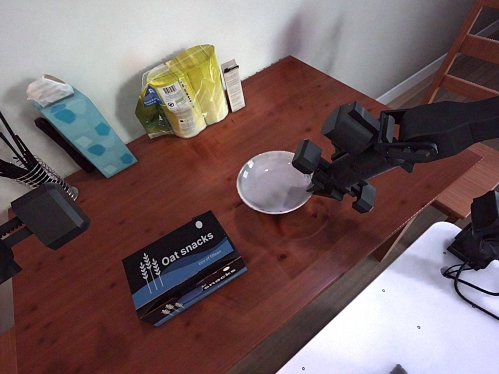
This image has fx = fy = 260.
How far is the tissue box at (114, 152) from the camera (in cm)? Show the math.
Physical size ≈ 11.0 cm
Edge pixels: (94, 165), (126, 146)
Size in pixels = √((126 - 94)² + (165 - 146)²) = 37 px
Distance = focal length × physical size / size in pixels = 260 × 11.0 / 37 = 77.3 cm
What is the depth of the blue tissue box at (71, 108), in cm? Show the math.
Physical size ≈ 11.1 cm
Edge pixels: (55, 126), (85, 95)
Size in pixels = √((85 - 55)² + (126 - 95)²) = 43 px
Distance = focal length × physical size / size in pixels = 260 × 11.1 / 43 = 67.1 cm
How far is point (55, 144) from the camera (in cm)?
82.8
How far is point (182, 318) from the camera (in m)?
0.570
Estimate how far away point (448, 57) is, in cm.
101.8
